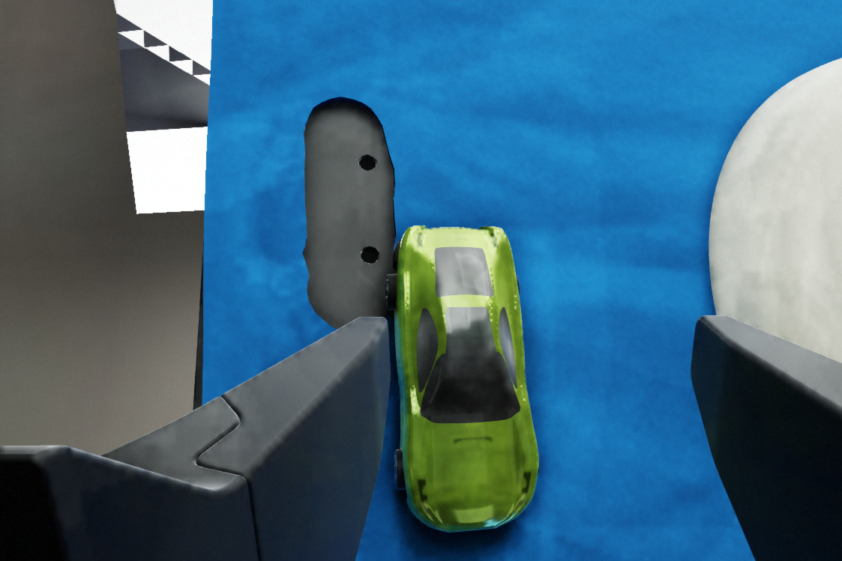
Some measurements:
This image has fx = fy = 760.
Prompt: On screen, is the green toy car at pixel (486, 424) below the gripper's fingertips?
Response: Yes.

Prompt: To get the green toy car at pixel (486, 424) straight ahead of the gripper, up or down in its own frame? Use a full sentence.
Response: To aim directly at the green toy car at pixel (486, 424), the end effector must shift, in its own frame, down.

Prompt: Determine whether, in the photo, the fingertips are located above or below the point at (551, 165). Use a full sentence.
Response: In the photo, the fingertips are below the point at (551, 165).

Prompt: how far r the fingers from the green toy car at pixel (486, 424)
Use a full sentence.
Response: From the end effector fingertips to the green toy car at pixel (486, 424) it is 7 centimeters.

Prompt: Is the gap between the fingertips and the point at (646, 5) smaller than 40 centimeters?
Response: yes

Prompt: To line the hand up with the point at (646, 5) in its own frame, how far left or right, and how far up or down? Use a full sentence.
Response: In the end effector's frame, pointing the fingers straight at the point at (646, 5) calls for a shift of 5 centimeters right and 4 centimeters up.

